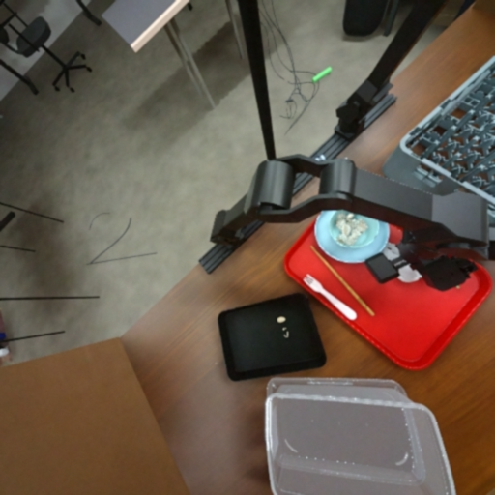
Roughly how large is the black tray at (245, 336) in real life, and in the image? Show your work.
Physical span ≈ 27.3 cm
Opposite edges: (222, 347), (317, 328)
Span in pixels = √((317 − 222)² + (347 − 328)²) = 97 px
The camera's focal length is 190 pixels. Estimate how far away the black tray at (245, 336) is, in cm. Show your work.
Depth = focal length × physical span ÷ span in pixels = 190 × 27.3 ÷ 97 = 53.5 cm
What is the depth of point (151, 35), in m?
1.140
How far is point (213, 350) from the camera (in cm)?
59.4
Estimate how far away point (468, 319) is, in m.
0.435
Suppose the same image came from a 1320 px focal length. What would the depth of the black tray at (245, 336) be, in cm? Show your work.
Depth = focal length × physical span ÷ span in pixels = 1320 × 27.3 ÷ 97 = 371.5 cm
